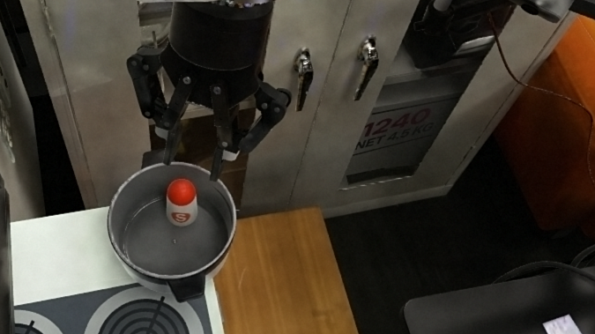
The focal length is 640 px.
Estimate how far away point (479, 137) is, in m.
1.44
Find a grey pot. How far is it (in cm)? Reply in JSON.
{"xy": [205, 244], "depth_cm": 67.1}
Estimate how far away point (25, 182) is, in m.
1.37
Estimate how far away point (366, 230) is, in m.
1.62
